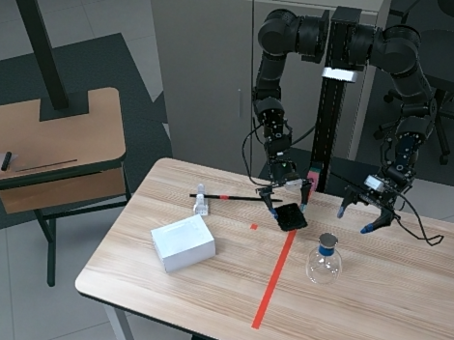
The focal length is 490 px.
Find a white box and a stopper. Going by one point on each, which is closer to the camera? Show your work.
White box: at (184, 241), depth ~ 138.9 cm
Stopper: at (328, 249), depth ~ 125.2 cm
Comparison: 125.2 < 138.9
Answer: stopper
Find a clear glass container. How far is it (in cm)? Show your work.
Pixel: (326, 269)
Edges: (306, 263), (341, 269)
Size in the image = sqrt((341 - 306)**2 + (269 - 263)**2) = 36 px
Physical size ~ 9.3 cm
Depth = focal length * physical size / size in the image = 490 * 9.3 / 36 = 126.6 cm
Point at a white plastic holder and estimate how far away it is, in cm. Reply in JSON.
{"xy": [202, 201], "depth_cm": 154.3}
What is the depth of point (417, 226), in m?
1.449
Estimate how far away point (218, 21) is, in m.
1.958
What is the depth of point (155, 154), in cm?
287.3
